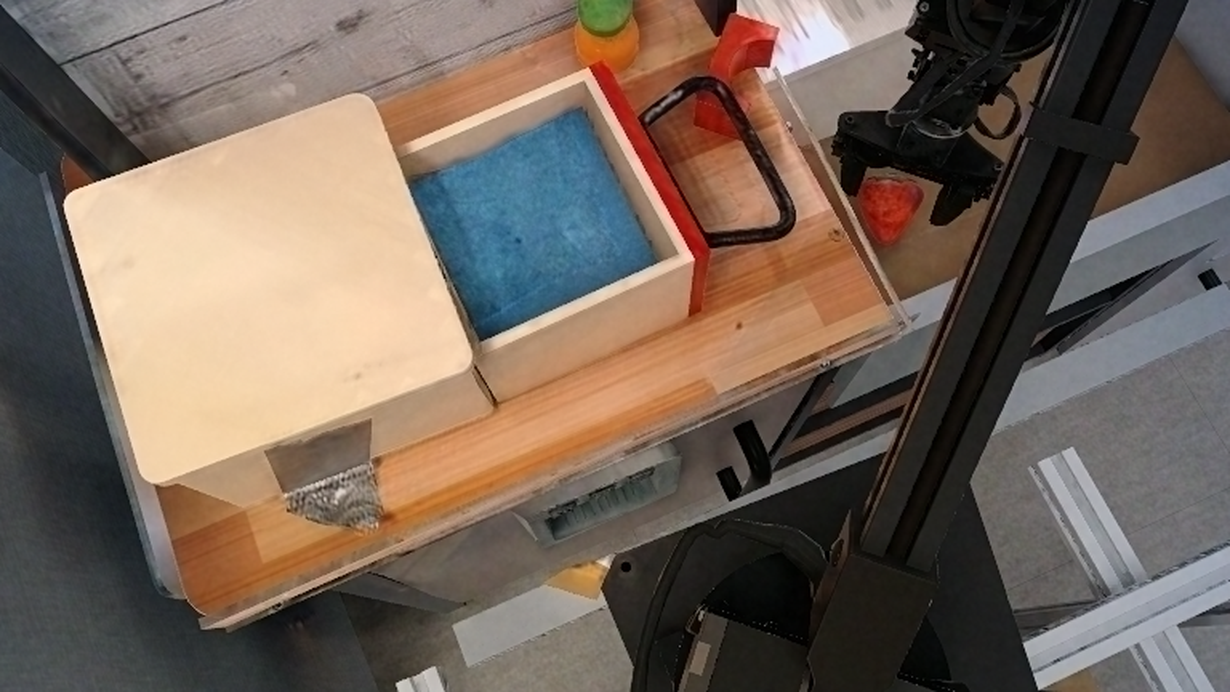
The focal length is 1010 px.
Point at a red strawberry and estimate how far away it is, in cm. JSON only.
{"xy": [899, 194], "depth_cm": 64.3}
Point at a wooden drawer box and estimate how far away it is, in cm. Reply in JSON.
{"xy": [298, 250], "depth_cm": 46.4}
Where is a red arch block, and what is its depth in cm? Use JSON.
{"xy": [748, 40], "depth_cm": 57.2}
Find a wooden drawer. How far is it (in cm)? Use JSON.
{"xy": [556, 358], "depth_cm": 51.2}
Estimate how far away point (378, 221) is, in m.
0.467
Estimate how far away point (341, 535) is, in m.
0.525
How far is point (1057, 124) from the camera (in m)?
0.234
